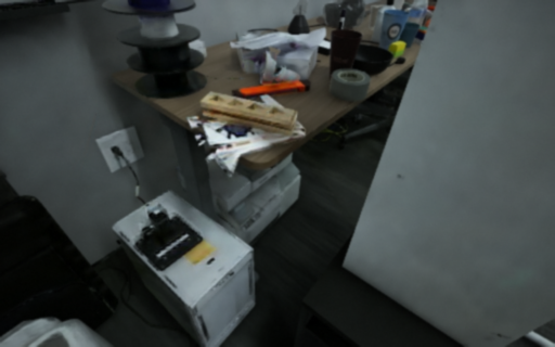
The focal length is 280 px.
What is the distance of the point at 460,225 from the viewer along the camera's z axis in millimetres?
402

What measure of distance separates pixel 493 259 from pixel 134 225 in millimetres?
852

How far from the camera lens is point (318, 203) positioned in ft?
4.749

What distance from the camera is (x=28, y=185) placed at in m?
0.828

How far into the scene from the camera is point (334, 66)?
32.38 inches

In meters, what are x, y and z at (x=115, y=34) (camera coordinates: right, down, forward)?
(-0.480, -0.412, 0.816)

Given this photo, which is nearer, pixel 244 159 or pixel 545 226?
pixel 545 226

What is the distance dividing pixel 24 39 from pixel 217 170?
0.686m

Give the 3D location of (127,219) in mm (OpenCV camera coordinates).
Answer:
(-456, 140, 838)

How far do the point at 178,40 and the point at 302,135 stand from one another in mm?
385

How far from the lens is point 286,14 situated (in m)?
1.314

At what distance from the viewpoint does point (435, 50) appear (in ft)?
1.024

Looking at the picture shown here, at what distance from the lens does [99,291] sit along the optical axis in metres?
0.909

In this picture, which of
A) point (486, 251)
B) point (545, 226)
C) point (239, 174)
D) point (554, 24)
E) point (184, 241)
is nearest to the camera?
point (554, 24)

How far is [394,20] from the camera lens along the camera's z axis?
998 mm

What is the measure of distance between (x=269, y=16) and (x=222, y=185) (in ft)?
2.583

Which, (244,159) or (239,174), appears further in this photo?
(239,174)

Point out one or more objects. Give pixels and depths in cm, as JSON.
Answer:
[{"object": "filament spool", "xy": [181, 56], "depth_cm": 72.0}, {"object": "tan block", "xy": [242, 116], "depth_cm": 62.4}]
